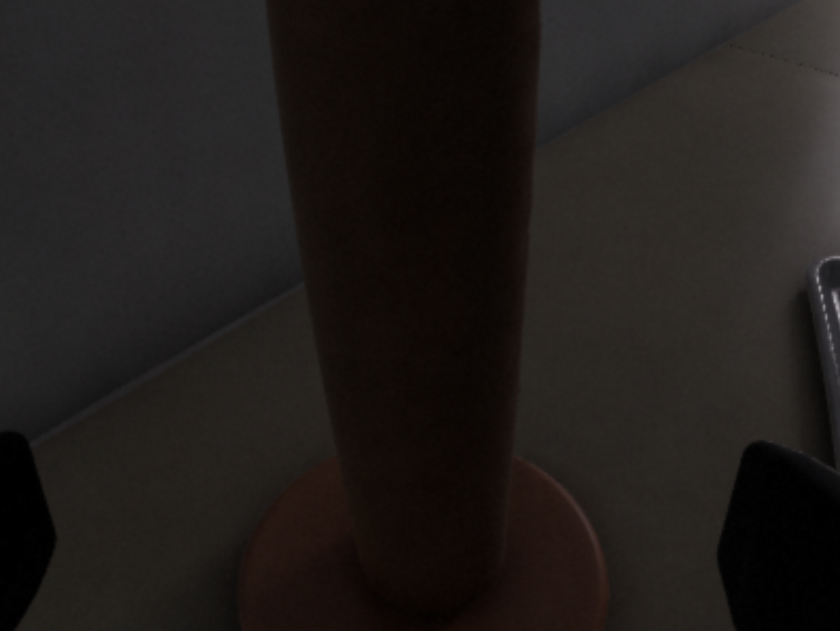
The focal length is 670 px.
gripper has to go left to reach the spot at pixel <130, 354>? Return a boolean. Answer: True
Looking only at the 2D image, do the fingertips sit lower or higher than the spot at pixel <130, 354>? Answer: Lower
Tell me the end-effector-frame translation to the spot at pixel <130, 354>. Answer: Left 0.144 metres / down 0.072 metres / forward 0.208 metres
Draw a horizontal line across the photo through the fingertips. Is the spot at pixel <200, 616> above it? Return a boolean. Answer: False
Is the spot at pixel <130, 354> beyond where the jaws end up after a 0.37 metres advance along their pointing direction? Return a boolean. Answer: False
